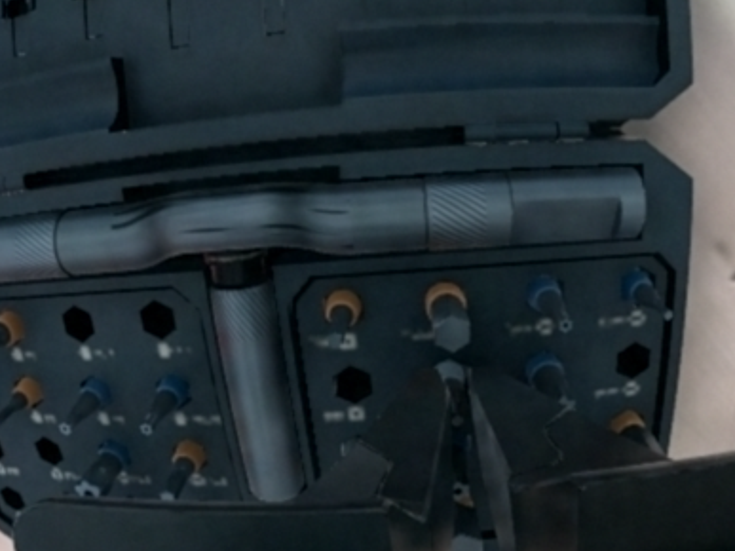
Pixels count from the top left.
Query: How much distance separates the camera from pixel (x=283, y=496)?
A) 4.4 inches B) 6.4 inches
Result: A
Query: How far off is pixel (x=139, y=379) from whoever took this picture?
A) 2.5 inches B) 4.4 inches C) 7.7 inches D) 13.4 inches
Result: B
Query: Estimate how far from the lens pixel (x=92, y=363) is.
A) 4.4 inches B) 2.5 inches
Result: A
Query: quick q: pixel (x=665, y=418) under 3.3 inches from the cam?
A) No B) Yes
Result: A
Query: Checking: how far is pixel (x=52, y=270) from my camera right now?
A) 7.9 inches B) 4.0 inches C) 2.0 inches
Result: B
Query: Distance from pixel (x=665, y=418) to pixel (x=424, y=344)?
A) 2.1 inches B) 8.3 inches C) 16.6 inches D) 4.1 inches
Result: A
